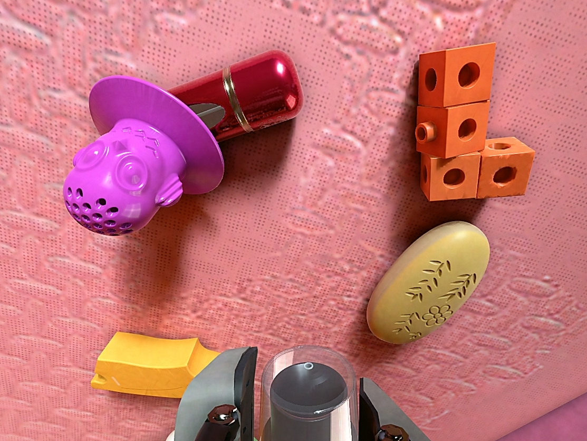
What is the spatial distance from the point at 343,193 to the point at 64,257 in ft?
0.519

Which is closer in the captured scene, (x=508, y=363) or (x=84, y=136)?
(x=84, y=136)

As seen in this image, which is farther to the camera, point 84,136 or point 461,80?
point 84,136

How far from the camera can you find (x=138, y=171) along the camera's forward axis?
0.356 ft

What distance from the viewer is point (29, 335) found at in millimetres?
203

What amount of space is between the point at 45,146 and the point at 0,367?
0.167m

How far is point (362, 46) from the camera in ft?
0.430

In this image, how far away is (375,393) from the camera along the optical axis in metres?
0.123

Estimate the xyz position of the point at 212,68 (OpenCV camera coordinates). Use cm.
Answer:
(-3.4, -6.5, 13.7)

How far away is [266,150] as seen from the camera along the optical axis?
151mm

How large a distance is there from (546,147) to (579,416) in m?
0.198

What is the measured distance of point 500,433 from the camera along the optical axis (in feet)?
0.771

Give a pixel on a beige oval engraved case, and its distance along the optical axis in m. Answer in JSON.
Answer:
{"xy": [428, 266], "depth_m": 0.147}

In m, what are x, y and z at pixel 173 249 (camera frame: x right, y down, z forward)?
(-0.066, 0.016, 0.176)

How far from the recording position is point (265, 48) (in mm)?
133

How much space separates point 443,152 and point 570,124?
6.8 cm

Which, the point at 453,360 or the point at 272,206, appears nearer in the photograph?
the point at 272,206

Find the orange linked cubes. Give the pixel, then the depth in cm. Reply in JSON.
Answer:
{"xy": [465, 125], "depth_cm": 13.0}

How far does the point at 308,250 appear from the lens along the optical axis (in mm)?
174
